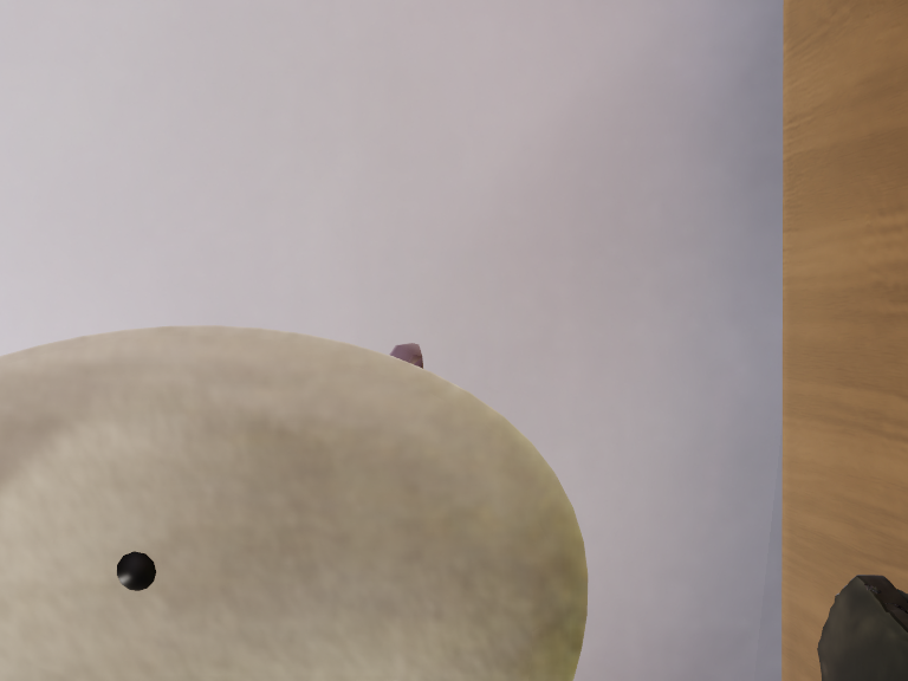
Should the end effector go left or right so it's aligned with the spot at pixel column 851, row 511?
right
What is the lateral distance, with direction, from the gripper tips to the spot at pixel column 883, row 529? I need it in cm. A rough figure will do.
right: 22 cm
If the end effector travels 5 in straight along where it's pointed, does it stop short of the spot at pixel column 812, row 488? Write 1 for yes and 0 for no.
1
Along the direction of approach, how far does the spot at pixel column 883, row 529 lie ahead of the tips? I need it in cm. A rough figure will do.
27 cm
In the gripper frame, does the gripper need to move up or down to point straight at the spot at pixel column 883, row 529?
down
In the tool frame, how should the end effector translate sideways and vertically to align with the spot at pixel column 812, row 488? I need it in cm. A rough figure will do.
right: 22 cm, down: 23 cm
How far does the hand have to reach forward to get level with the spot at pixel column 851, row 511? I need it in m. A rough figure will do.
0.29 m
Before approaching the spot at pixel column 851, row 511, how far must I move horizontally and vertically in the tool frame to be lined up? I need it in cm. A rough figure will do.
right: 22 cm, down: 22 cm
